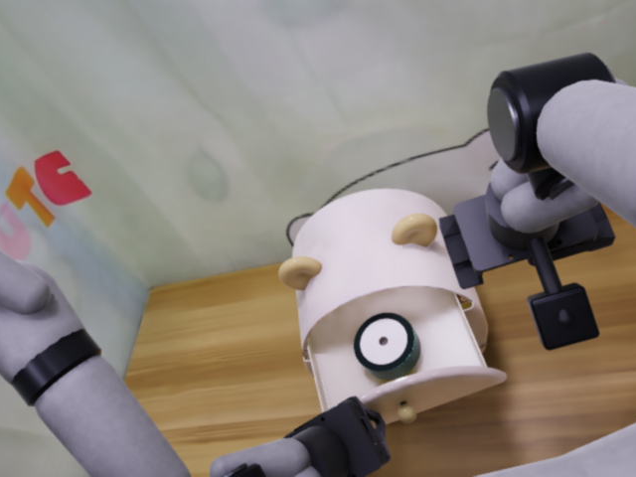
From where the picture was taken, the green ribbon spool near (385, 352) is about 70.9 cm away.
The camera is separated from the spot at pixel (561, 328) by 49.1 cm.
The straight-line distance between the green ribbon spool near (385, 352) and the spot at pixel (215, 476) is 26.3 cm.
Comparing the spot at pixel (605, 444) with the spot at pixel (548, 206), the nearer to the camera is the spot at pixel (605, 444).
The camera is separated from the spot at pixel (442, 324) by 73.3 cm.
The distance separating the spot at pixel (206, 442) and the spot at pixel (548, 206) is roughly 69.0 cm.
The camera sees the spot at pixel (206, 442) at a depth of 95.4 cm.
